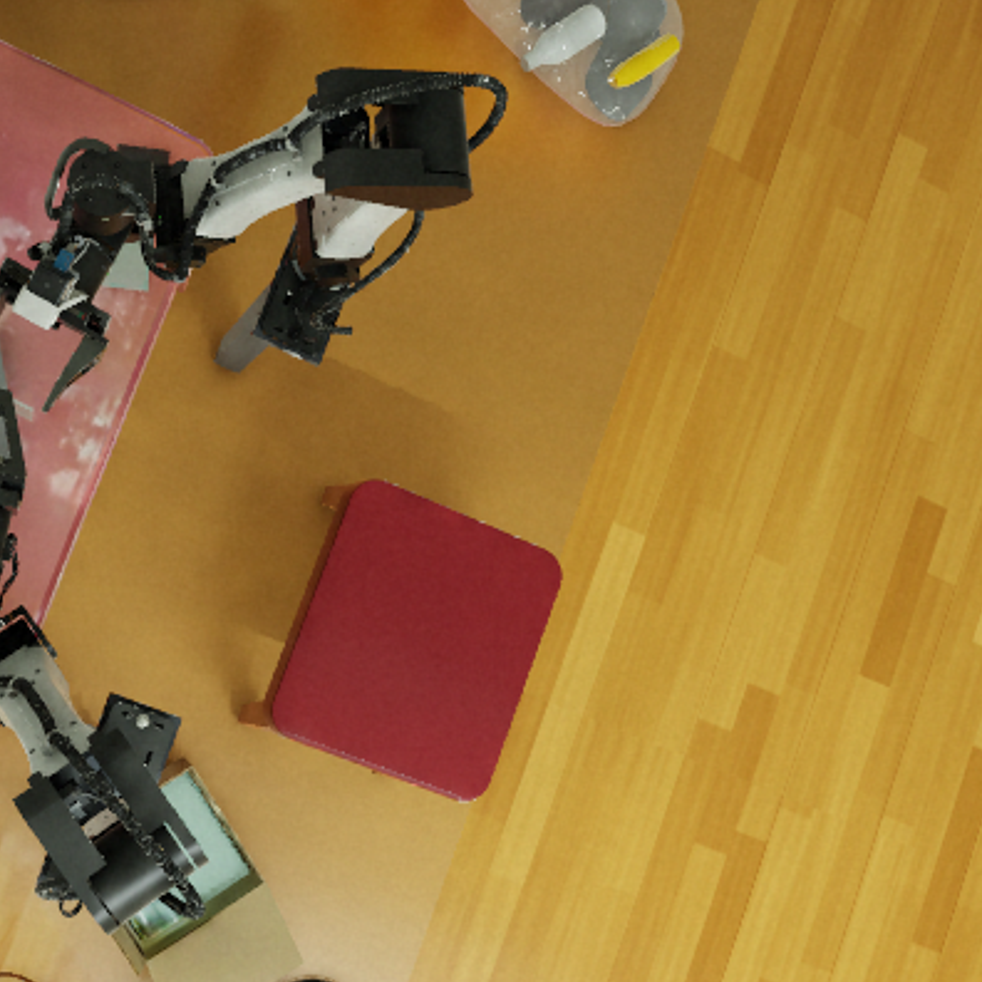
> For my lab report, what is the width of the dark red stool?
My estimate is 1 ft.
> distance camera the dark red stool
It's 5 ft away.
